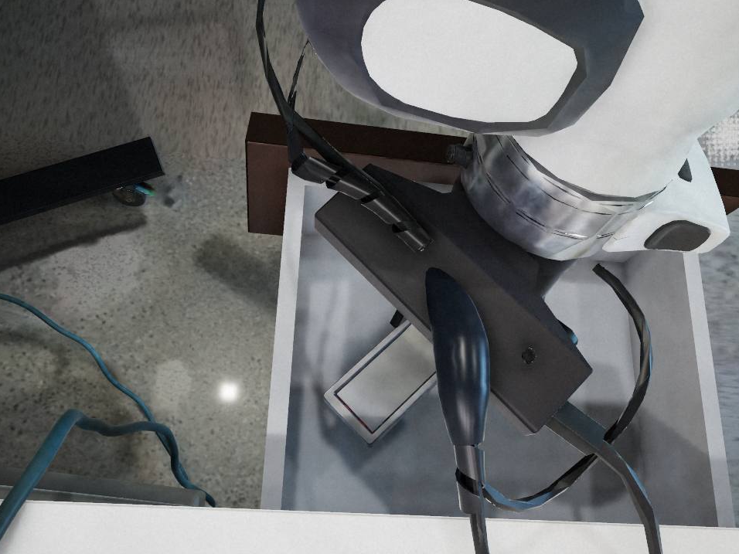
How far is the point at (x=253, y=48) from where the picture was taken? Report lengths in inches. Answer in a sentence. -> The point at (x=253, y=48) has a depth from the camera of 56.6 in.
Give me the depth of the point at (x=117, y=155). Report lengths in inches. Answer in a sentence. -> The range from the camera to the point at (x=117, y=155) is 47.9 in.
Depth to the point at (x=204, y=496), please. Report lengths in inches. Answer in a sentence. -> From the viewpoint of this photo, the point at (x=204, y=496) is 17.4 in away.
